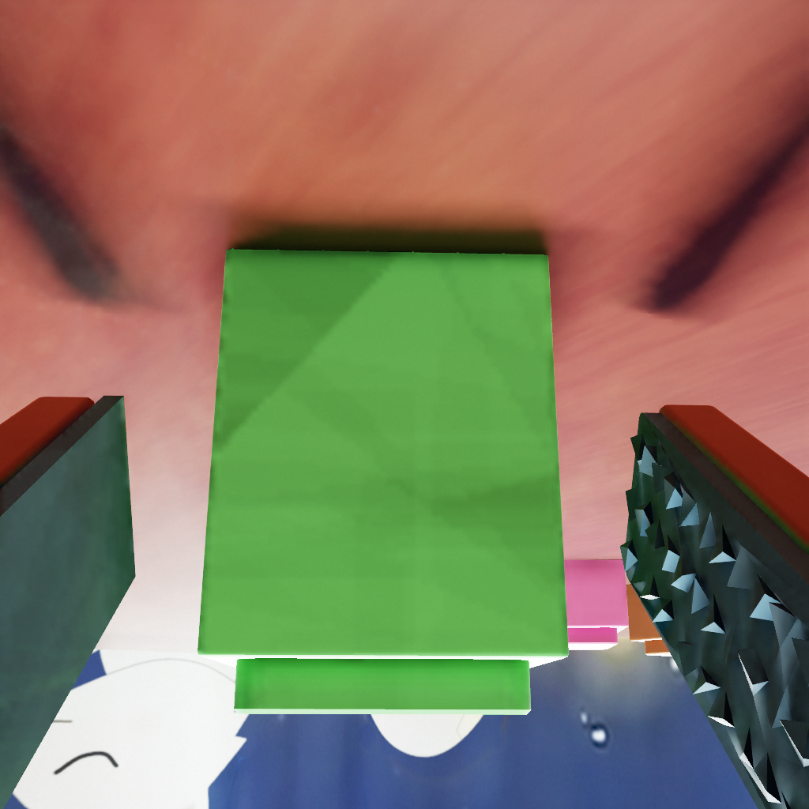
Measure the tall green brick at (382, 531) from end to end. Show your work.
Real span ≈ 4.3 cm
Edge pixels: (382, 714), (384, 251)
Apparent span = sqrt((384 - 382)^2 + (714 - 251)^2) = 463 px
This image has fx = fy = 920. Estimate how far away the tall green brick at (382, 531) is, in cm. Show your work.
Depth = focal length * real span / apparent span = 920 * 4.3 / 463 = 8.5 cm
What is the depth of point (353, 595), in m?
0.080
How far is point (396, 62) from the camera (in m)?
0.064
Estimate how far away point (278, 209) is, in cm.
8.3
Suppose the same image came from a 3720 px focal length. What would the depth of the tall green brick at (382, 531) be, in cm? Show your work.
Depth = focal length * real span / apparent span = 3720 * 4.3 / 463 = 34.5 cm
